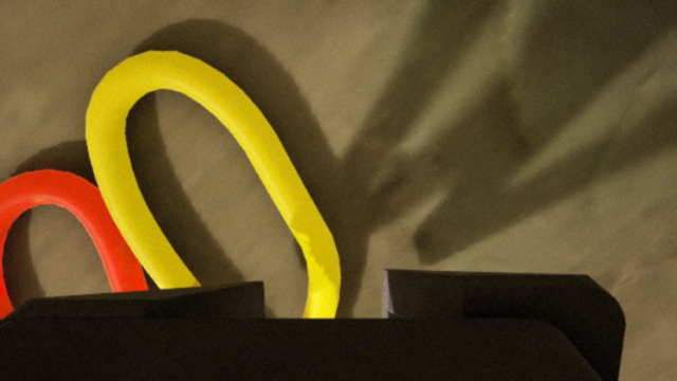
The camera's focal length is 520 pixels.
How far is the scissors seen at <135, 231> from where the picture was taken? [mm]
134 mm
Please report how much more distance separates the camera from the spot at <108, 265> than from the spot at <395, 369>. [mm]
84 mm
Range to the spot at <123, 309>? [mm]
64 mm
Find the distance between the spot at <455, 322> and the camera. [mm]
61 mm
